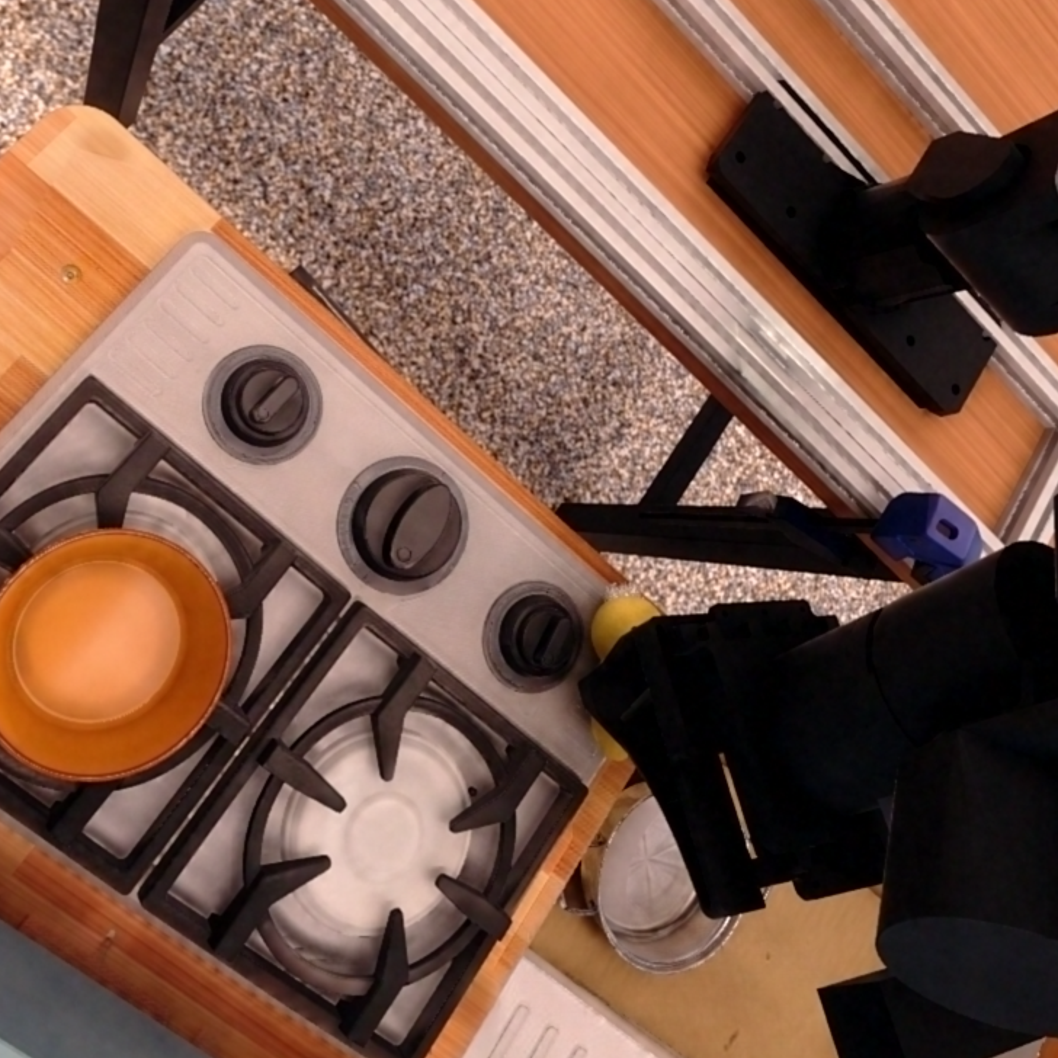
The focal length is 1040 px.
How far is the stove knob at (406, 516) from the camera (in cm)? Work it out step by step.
Actual span ≈ 4.7 cm
Opposite edges: (406, 467), (406, 580)
Span in the image = 580 − 467 = 113 px
Depth = focal length × actual span / span in the image = 1040 × 4.7 / 113 = 43.3 cm
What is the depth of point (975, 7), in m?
0.629
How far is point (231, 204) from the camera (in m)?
0.980
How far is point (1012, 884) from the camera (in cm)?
23.7
